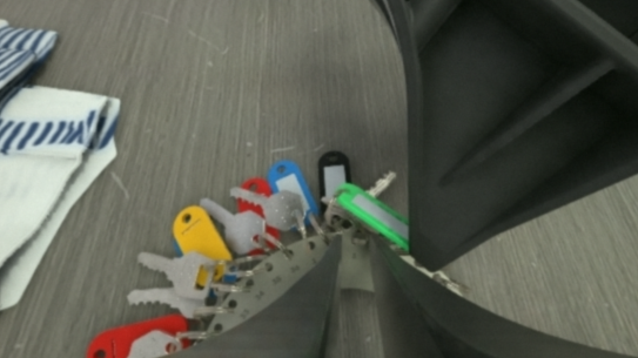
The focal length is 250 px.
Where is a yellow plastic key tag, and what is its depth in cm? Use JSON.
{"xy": [213, 243], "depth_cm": 14.1}
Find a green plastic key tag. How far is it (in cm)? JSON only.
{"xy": [363, 203], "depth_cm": 11.1}
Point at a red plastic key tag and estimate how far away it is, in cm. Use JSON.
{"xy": [116, 346], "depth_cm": 12.7}
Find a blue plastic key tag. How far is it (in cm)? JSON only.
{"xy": [295, 181], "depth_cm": 16.6}
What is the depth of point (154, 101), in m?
0.192
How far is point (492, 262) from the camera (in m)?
0.154
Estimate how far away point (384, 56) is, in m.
0.216
